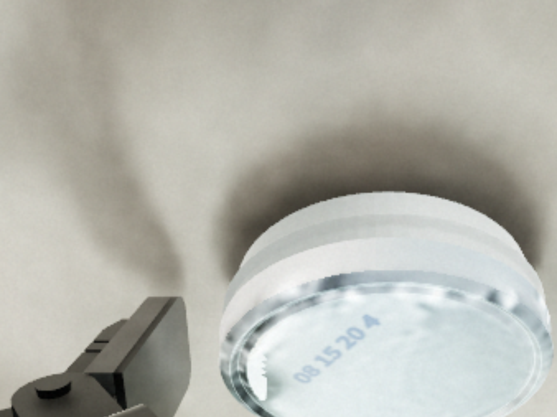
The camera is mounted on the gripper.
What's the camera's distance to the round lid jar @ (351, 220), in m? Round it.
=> About 0.12 m from the camera.
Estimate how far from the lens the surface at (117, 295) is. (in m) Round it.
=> Approximately 0.16 m.
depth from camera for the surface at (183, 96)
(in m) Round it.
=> It's 0.12 m away.
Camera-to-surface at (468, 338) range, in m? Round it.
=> 0.12 m from the camera.
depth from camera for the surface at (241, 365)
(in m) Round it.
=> Looks like 0.14 m.
